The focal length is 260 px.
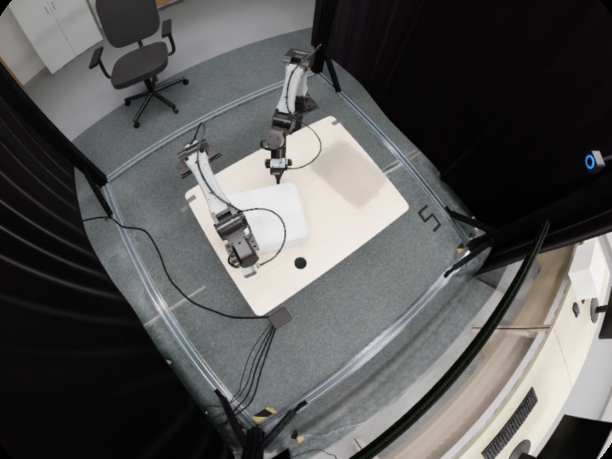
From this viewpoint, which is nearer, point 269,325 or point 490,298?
point 269,325

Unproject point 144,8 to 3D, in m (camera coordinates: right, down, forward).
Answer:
(-1.198, -1.641, 1.128)

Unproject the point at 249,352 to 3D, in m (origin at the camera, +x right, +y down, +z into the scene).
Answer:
(-0.338, 0.731, 1.384)

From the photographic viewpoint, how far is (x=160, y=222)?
5.056 feet

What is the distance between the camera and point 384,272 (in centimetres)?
161.9

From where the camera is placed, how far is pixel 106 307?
1.061 metres

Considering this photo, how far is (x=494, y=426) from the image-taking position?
69.2 cm

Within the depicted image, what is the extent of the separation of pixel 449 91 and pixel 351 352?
70.58 inches

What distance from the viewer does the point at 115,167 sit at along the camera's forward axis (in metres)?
1.612

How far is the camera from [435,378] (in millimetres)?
1437

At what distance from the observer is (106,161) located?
161.8 cm

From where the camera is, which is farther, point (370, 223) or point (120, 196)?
point (120, 196)

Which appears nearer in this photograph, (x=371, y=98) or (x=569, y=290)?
(x=569, y=290)

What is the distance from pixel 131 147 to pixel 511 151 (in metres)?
2.706

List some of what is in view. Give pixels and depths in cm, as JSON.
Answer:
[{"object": "clear plastic lid", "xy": [346, 164], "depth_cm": 111.5}]

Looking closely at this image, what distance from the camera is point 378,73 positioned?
1800 mm

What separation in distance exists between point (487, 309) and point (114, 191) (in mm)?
3035

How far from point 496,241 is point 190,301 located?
205.2cm
